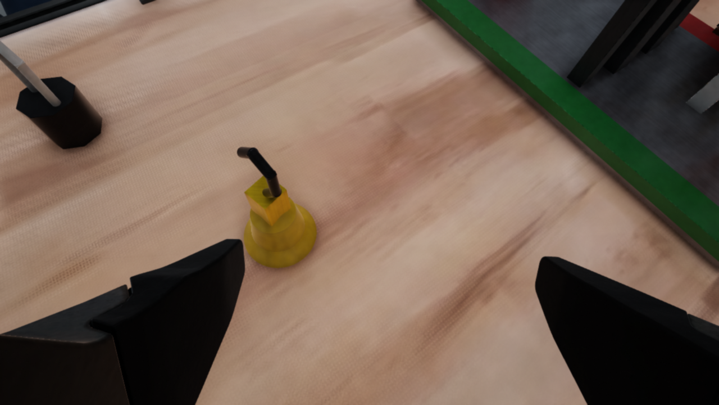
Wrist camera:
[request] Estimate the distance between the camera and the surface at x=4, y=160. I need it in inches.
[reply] approximately 8 inches
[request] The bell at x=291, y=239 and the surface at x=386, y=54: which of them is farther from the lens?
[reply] the surface at x=386, y=54
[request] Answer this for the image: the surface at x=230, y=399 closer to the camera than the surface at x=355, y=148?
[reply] yes
